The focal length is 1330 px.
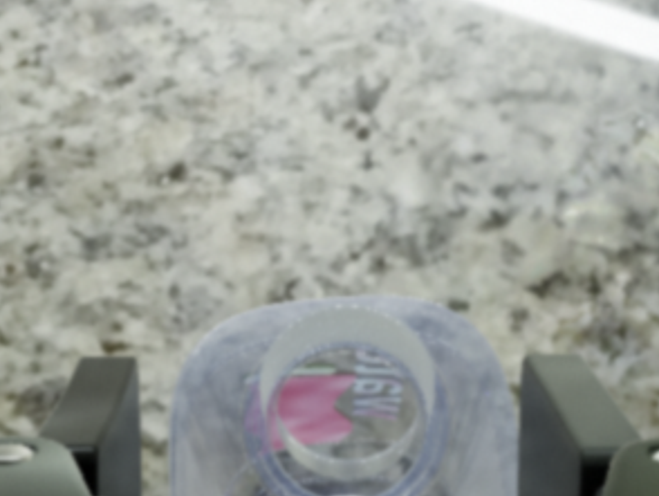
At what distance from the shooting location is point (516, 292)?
1.257 ft

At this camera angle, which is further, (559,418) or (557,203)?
(557,203)

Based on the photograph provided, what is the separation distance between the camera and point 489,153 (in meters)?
0.400

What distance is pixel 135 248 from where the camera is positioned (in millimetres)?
389

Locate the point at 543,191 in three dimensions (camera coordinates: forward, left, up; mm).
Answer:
(395, -63, 17)

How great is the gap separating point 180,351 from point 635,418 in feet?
0.422

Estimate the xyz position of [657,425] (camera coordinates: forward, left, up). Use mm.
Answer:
(368, -91, -49)

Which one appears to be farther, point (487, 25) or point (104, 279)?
point (487, 25)

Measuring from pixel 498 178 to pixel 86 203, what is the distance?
0.123m

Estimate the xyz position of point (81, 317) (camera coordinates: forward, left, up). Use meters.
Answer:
(0.381, 0.071, -0.020)

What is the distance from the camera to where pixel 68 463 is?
4.61 inches

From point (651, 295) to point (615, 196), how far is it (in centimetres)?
3.2

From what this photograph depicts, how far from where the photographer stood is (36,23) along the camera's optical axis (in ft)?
1.370

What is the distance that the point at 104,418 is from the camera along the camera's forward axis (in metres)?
0.137

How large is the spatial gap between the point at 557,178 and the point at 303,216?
0.076m

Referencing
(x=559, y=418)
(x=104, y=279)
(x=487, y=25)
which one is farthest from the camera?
(x=487, y=25)

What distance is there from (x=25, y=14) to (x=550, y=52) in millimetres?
164

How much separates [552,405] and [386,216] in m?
0.249

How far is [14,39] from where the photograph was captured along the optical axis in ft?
1.364

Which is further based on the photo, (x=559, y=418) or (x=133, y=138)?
(x=133, y=138)

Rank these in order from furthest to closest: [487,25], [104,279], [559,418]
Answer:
[487,25] > [104,279] > [559,418]

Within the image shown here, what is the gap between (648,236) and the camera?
0.390 meters

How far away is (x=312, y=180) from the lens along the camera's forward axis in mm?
397
